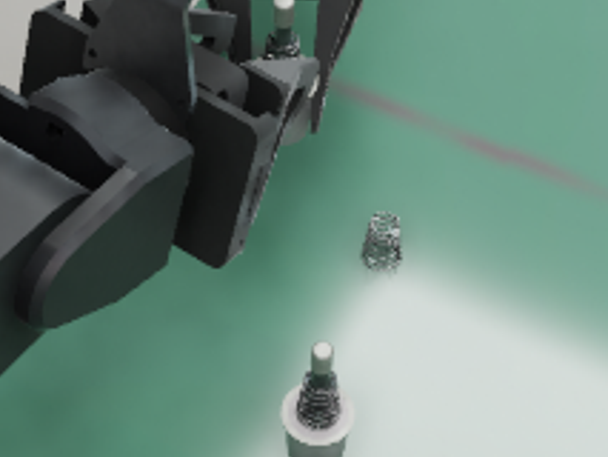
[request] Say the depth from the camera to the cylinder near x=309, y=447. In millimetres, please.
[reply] 673 millimetres or so.
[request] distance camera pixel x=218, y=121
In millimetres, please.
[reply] Looks like 577 millimetres.
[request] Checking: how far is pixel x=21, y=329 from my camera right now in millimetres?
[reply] 535 millimetres.
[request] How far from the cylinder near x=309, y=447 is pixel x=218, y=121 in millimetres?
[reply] Just about 163 millimetres.
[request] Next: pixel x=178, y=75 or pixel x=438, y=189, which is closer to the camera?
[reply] Pixel x=178, y=75.
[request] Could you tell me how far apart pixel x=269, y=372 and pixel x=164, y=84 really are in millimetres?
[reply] Looks like 188 millimetres.
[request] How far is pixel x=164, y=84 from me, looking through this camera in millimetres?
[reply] Estimated at 579 millimetres.
